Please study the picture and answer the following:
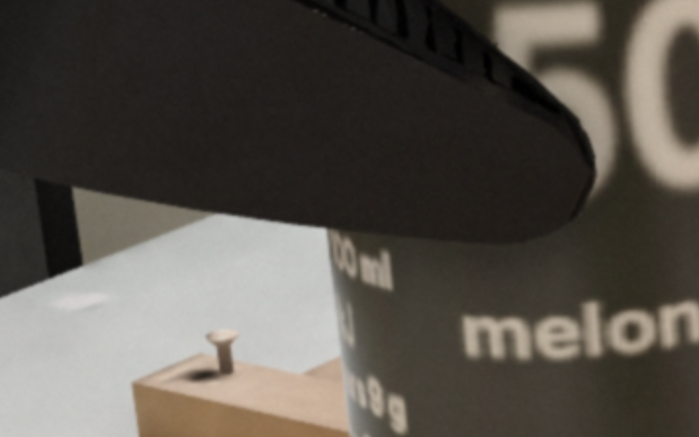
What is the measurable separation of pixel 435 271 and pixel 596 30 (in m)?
0.028

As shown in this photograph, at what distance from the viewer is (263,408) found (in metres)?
0.508

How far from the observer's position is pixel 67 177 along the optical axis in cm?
20.9

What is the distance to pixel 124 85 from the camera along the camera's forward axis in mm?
205

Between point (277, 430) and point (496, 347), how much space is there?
28.1cm

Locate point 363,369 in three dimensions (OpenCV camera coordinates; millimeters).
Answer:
(1, 15, 241)

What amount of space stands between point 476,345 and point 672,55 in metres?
0.033

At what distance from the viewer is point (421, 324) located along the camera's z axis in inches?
9.09

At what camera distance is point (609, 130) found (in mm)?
219

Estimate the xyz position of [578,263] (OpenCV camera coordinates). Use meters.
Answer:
(0.021, 0.004, 0.222)

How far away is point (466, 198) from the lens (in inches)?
8.46

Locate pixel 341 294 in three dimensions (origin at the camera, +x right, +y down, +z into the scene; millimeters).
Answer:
(-1, 8, 243)

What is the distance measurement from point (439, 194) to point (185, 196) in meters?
0.023

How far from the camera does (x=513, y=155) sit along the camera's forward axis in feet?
0.700

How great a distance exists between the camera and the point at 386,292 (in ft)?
0.766

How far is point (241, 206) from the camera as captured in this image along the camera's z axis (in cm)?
21.2
